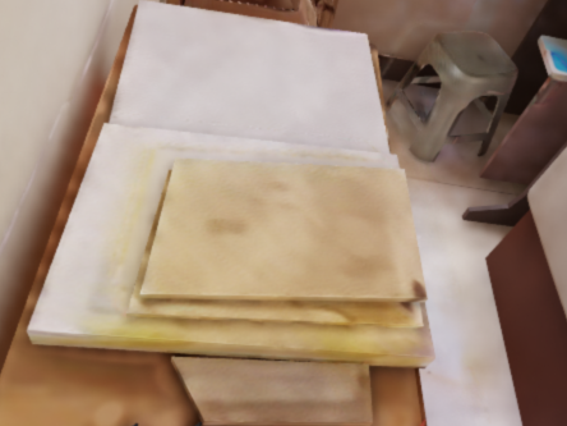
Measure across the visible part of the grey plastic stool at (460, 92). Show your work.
Actual span ≈ 39.5 cm
Endpoints: (414, 155), (497, 43)
Span in pixels = √((497 − 414)² + (155 − 43)²) = 139 px
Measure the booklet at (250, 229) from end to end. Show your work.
Actual span ≈ 21.1 cm
Endpoints: (157, 228), (416, 231)
Span in pixels = √((416 − 157)² + (231 − 228)²) = 259 px
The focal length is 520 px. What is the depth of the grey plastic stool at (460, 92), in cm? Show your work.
Distance from the camera = focal length × actual span ÷ span in pixels = 520 × 39.5 ÷ 139 = 147.8 cm
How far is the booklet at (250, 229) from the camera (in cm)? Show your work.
Distance from the camera = focal length × actual span ÷ span in pixels = 520 × 21.1 ÷ 259 = 42.4 cm
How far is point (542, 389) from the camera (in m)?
1.091
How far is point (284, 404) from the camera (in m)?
0.356
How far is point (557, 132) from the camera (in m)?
1.449
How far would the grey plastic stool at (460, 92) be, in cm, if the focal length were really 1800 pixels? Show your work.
Distance from the camera = focal length × actual span ÷ span in pixels = 1800 × 39.5 ÷ 139 = 511.5 cm
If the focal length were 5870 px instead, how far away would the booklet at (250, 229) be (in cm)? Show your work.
Distance from the camera = focal length × actual span ÷ span in pixels = 5870 × 21.1 ÷ 259 = 478.2 cm
